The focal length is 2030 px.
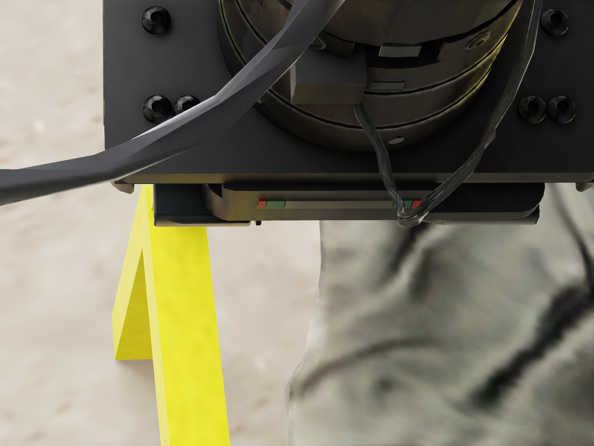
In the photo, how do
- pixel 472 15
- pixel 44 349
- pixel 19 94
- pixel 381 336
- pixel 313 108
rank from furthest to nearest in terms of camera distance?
pixel 19 94
pixel 44 349
pixel 381 336
pixel 313 108
pixel 472 15

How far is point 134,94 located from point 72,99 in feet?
2.392

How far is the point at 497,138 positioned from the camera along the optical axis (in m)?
0.406

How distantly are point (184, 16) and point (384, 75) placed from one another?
0.061 metres

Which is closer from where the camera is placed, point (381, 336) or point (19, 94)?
point (381, 336)

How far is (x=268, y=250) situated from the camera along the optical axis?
109.8 centimetres

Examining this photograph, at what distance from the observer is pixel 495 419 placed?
19.07 inches

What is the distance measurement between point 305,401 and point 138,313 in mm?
528

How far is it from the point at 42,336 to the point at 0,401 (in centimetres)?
4.3

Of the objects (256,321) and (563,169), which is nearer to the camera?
(563,169)

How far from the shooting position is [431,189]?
407mm

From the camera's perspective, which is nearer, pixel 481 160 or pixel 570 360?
pixel 481 160

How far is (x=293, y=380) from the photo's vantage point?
488 millimetres

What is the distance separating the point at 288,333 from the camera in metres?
1.076

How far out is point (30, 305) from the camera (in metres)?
1.059

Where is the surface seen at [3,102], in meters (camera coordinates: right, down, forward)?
(-0.161, -0.066, 1.115)

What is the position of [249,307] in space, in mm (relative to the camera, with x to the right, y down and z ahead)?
(-25, 45, 1080)

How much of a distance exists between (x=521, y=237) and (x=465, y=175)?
6.84 inches

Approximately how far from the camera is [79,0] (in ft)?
3.791

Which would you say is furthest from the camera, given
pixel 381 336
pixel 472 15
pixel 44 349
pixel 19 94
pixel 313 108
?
pixel 19 94

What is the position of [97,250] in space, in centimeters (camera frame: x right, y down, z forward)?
(-10.6, 1.5, 108.1)

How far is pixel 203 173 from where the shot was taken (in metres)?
0.398

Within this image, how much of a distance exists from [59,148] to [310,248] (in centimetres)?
14.7
